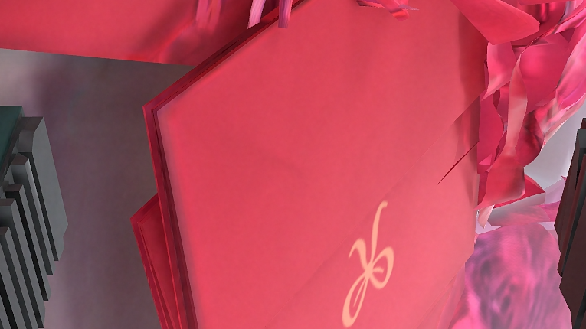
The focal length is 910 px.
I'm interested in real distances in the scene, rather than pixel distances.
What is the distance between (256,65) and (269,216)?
35 millimetres

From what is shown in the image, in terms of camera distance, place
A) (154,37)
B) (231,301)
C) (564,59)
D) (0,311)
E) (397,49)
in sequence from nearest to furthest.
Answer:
(0,311)
(154,37)
(231,301)
(397,49)
(564,59)

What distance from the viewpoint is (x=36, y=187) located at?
0.13 m

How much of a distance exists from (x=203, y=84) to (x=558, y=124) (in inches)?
7.72

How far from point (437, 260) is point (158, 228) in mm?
146

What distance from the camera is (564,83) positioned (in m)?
0.27

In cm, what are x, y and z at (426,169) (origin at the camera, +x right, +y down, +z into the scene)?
(3.9, 0.1, 26.2)

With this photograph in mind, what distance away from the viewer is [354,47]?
199 mm

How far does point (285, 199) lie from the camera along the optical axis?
0.630 feet

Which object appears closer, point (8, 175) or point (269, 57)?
point (8, 175)

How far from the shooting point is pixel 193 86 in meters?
0.15

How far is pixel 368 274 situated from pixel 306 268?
0.148ft

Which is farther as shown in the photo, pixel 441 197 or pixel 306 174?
pixel 441 197

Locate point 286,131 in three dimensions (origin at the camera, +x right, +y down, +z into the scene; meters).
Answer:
(-0.001, -0.007, 0.185)

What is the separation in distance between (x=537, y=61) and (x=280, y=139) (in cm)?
12.9

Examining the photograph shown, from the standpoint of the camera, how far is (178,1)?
0.17 meters

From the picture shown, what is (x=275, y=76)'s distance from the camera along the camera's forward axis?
0.18m

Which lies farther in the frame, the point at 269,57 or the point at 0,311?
the point at 269,57

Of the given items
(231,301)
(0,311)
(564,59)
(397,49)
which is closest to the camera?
(0,311)

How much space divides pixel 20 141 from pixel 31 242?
0.01 metres

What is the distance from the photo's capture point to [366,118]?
0.700ft

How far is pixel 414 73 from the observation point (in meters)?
0.23

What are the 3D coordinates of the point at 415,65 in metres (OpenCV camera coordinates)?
(0.031, -0.025, 0.228)
